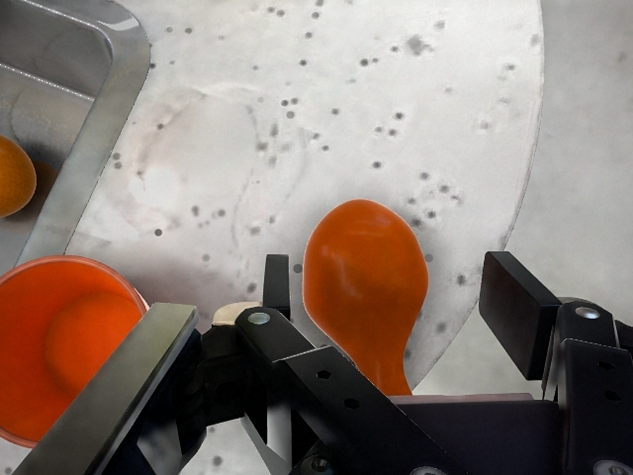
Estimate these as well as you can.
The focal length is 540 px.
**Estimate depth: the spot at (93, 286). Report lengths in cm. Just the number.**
19.8

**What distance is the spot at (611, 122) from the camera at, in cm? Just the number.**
83.7

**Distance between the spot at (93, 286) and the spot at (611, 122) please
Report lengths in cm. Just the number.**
85.3

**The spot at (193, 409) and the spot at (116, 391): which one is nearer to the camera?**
spot at (116, 391)

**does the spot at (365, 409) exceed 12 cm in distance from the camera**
No

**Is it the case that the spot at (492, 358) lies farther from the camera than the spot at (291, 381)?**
Yes

